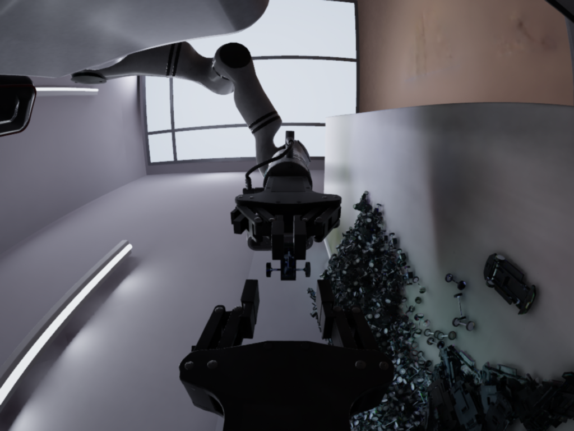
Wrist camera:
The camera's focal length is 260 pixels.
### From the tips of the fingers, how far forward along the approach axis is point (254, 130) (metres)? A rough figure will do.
0.33 m.

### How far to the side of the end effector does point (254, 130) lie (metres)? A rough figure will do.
Left 0.06 m.

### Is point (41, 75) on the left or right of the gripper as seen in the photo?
Left.

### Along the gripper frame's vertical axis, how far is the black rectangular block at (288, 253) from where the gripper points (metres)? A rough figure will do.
Up 0.02 m.

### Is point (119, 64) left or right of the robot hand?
Left.

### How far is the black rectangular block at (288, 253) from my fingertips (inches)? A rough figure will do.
1 in.

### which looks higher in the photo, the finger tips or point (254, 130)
Point (254, 130).

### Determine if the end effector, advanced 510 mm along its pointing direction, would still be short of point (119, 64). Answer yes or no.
No.

